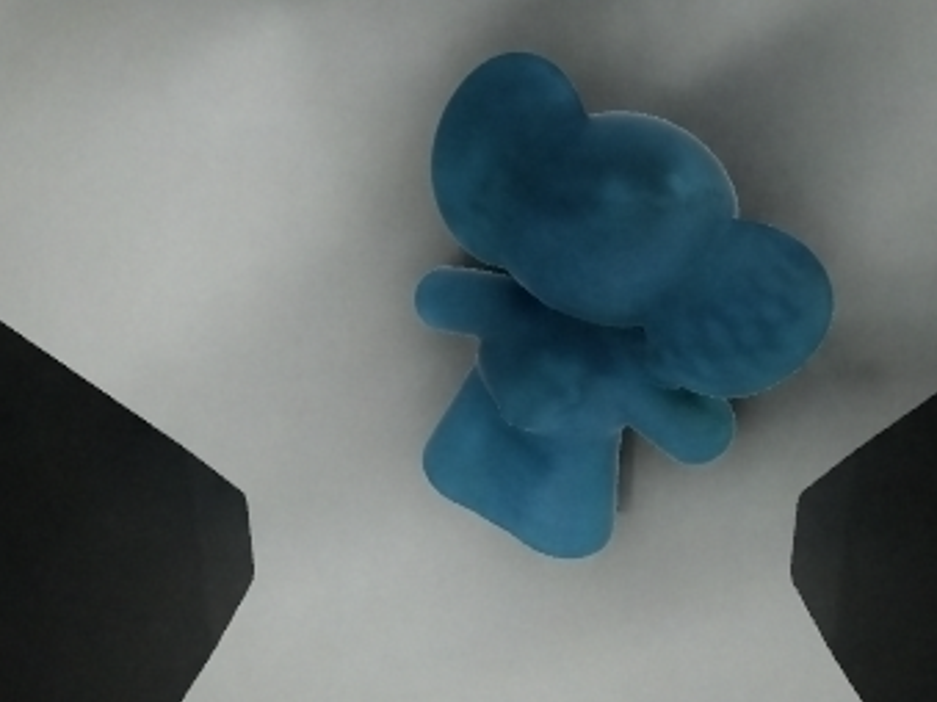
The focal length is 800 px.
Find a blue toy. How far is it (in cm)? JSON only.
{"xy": [579, 280], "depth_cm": 13.8}
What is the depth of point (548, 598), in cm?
19.5
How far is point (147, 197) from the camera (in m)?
0.221
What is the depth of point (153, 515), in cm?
7.2
